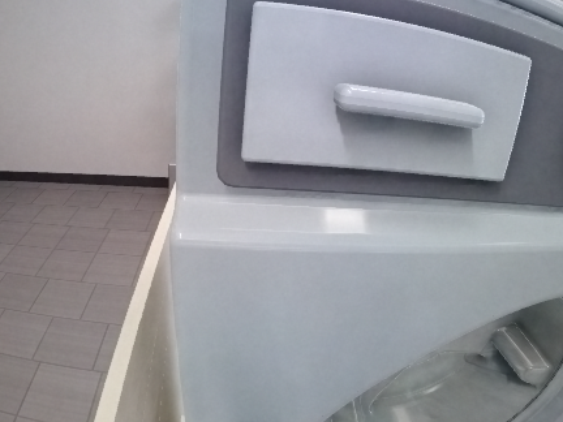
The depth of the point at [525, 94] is 4.7 inches.
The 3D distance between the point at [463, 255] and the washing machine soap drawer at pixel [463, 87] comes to 2.4 inches.
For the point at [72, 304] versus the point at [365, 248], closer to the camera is the point at [365, 248].
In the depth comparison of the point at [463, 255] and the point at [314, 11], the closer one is the point at [314, 11].
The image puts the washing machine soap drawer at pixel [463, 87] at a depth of 4.4 inches.
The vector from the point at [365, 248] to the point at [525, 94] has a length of 3.4 inches.
